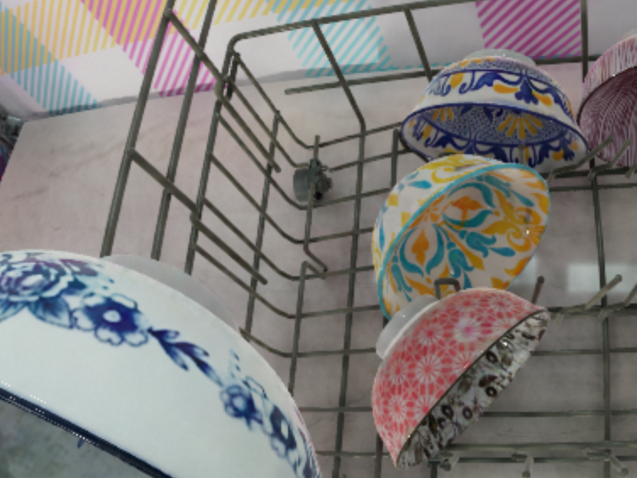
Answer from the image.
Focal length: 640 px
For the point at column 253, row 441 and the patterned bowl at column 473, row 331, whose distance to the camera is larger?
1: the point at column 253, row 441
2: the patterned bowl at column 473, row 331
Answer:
2: the patterned bowl at column 473, row 331
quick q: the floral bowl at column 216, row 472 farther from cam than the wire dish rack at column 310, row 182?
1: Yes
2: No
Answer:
2: No
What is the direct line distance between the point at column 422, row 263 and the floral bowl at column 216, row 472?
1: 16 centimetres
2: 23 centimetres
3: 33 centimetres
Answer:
3: 33 centimetres
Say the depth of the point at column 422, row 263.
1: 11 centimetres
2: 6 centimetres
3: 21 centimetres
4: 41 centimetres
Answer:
4: 41 centimetres
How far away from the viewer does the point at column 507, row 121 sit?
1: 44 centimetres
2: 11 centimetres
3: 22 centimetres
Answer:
1: 44 centimetres
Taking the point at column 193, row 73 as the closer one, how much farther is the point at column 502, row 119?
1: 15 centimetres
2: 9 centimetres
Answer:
2: 9 centimetres
